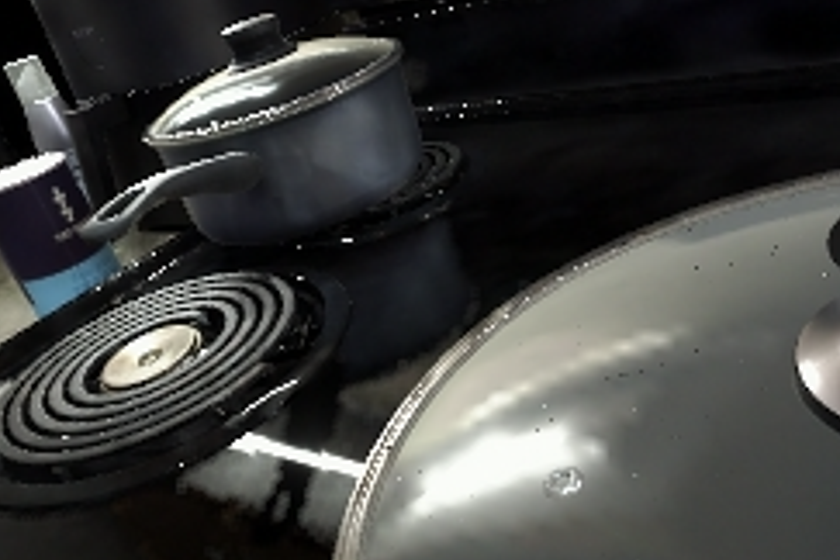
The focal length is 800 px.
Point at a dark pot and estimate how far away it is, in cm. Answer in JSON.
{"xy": [264, 178], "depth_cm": 52.0}
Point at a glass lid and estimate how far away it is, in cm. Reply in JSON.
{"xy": [236, 101], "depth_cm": 51.5}
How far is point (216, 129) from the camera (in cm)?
50.3
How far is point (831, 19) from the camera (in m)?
0.53
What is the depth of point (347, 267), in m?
0.53
